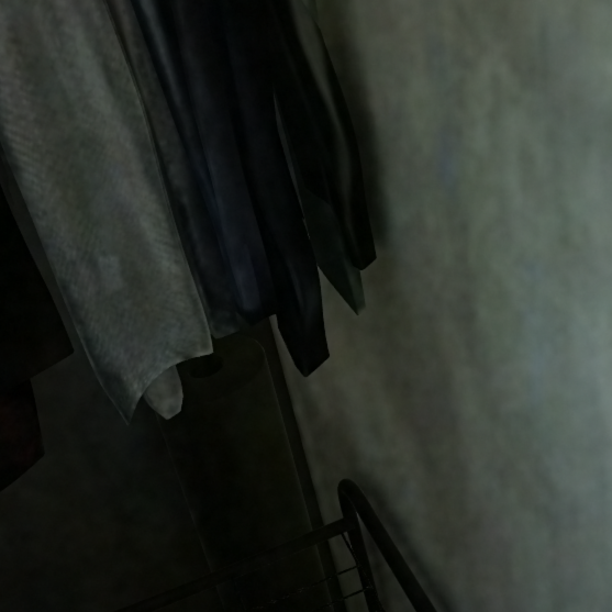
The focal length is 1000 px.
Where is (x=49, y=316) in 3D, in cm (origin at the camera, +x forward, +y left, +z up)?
(57.5, 14.7, -0.6)

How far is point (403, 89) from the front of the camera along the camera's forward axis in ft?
1.481

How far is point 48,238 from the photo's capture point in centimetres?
51.7

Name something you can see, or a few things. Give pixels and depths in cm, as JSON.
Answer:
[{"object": "wire shoe rack", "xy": [349, 523], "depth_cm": 92.9}, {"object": "grey hanging shirt", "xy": [64, 145], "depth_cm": 50.4}, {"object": "dark shirt", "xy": [325, 174], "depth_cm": 52.2}]

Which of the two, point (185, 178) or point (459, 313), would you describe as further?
point (185, 178)

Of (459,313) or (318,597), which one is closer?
(459,313)

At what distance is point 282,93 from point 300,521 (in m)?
0.673

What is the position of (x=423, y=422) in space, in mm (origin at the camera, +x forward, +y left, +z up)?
(620, -73, -72)

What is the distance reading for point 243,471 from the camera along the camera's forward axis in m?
1.027

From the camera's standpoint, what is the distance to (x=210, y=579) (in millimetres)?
906

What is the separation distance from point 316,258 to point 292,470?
1.657 feet

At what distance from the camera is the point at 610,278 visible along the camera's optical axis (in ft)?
1.066

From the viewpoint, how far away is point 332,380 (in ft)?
2.860

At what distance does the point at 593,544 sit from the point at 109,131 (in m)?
0.305

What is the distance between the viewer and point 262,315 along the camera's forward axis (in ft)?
1.883

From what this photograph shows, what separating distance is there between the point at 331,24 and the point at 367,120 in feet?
0.178

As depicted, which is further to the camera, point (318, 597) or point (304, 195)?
point (318, 597)

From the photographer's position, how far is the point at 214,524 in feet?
3.503
